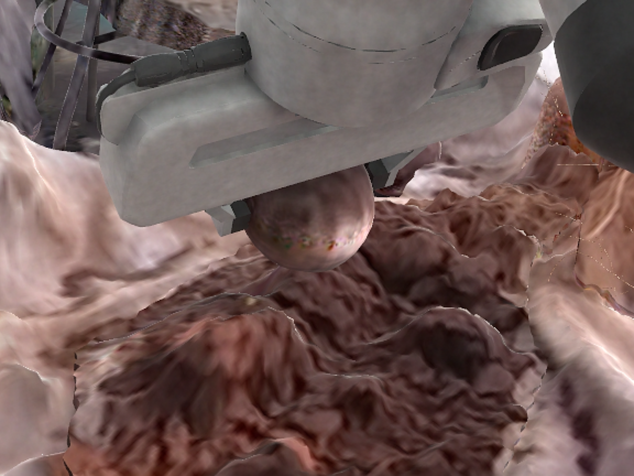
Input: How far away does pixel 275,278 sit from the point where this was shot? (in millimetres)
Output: roughly 576 millimetres
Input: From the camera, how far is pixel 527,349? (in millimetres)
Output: roughly 534 millimetres
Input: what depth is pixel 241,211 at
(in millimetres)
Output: roughly 486 millimetres
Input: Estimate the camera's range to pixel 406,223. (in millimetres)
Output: roughly 609 millimetres
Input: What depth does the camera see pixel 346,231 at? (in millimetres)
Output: roughly 487 millimetres
